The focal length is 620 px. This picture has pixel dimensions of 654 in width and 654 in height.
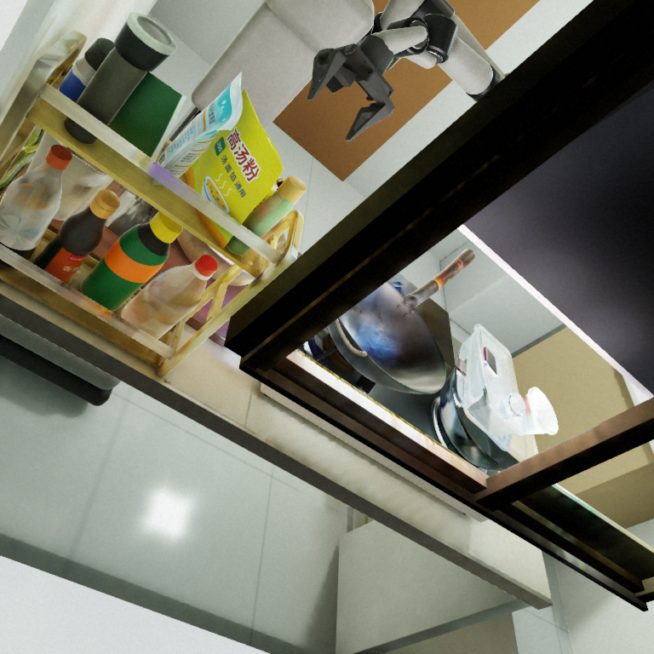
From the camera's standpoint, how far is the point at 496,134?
68.0 centimetres

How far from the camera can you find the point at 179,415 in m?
2.103

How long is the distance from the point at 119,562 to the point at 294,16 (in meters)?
1.425

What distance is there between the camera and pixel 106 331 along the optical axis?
1.058 metres

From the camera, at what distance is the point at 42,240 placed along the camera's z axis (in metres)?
1.064

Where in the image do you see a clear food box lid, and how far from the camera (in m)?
(497,376), 1.346 m

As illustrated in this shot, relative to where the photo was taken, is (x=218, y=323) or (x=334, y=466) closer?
(x=218, y=323)

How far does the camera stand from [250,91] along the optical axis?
1.339 m

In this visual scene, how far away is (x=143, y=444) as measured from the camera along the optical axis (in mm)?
1944

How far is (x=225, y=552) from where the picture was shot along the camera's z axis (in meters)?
1.944

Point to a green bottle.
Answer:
(142, 248)

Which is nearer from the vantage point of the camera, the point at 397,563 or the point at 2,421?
the point at 2,421

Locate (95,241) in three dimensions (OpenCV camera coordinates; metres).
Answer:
(-0.363, -0.134, 0.975)

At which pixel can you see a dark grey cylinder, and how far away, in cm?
(108, 75), 75.9 cm

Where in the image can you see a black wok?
[379,341]

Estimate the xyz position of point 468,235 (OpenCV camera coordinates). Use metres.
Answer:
(0.213, -0.138, 0.934)

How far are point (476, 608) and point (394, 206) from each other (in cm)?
138.4

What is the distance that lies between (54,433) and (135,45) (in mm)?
1319

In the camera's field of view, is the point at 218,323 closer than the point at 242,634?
Yes

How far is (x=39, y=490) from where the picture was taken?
1.642m

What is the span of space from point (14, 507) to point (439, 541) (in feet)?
3.488
